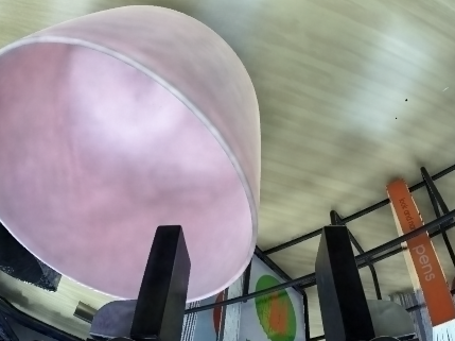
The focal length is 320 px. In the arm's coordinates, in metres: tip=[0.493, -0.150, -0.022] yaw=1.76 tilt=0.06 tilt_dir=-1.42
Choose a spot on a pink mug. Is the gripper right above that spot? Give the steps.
Pink mug: pixel (143, 94)
Going straight down, the gripper lands at: (253, 234)
Gap right in the image ≈ -0.067 m
Gap up in the image ≈ 0.010 m
Image right, in the arm's axes = (cos(yaw), sin(yaw)) = (cos(1.76), sin(1.76)) = (-0.188, 0.982)
Image up, in the arm's axes = (-sin(yaw), cos(yaw)) = (-0.982, -0.188)
Move = gap right × image right + gap up × image up = -0.067 × (-0.188, 0.982) + 0.010 × (-0.982, -0.188) = (0.003, -0.068) m
Goal = tip + move = (0.493, -0.150) + (0.003, -0.068) = (0.496, -0.218) m
Distance to move = √(0.003² + (-0.068)²) = 0.068 m
Lined up (within 0.02 m)? 0.068 ≥ 0.02, so no
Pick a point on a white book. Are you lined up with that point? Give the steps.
White book: pixel (264, 322)
Going straight down, the gripper lands at: (253, 234)
Gap right in the image ≈ 0.004 m
Gap up in the image ≈ -0.132 m
Image right, in the arm's axes = (cos(yaw), sin(yaw)) = (cos(1.76), sin(1.76)) = (-0.188, 0.982)
Image up, in the arm's axes = (-sin(yaw), cos(yaw)) = (-0.982, -0.188)
Move = gap right × image right + gap up × image up = 0.004 × (-0.188, 0.982) + (-0.132) × (-0.982, -0.188) = (0.129, 0.029) m
Goal = tip + move = (0.493, -0.150) + (0.129, 0.029) = (0.622, -0.121) m
Distance to move = √(0.129² + 0.029²) = 0.132 m
Lined up (within 0.02 m)? 0.132 ≥ 0.02, so no
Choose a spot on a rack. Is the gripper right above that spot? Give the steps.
Rack: pixel (429, 181)
Going straight down, the gripper lands at: (253, 234)
Gap right in the image ≈ 0.099 m
Gap up in the image ≈ -0.032 m, ignoring height (the point only appears above the landing spot because of the viewpoint)
Image right, in the arm's axes = (cos(yaw), sin(yaw)) = (cos(1.76), sin(1.76)) = (-0.188, 0.982)
Image up, in the arm's axes = (-sin(yaw), cos(yaw)) = (-0.982, -0.188)
Move = gap right × image right + gap up × image up = 0.099 × (-0.188, 0.982) + (-0.032) × (-0.982, -0.188) = (0.013, 0.103) m
Goal = tip + move = (0.493, -0.150) + (0.013, 0.103) = (0.506, -0.047) m
Distance to move = √(0.013² + 0.103²) = 0.104 m
Lined up (within 0.02 m)? 0.104 ≥ 0.02, so no
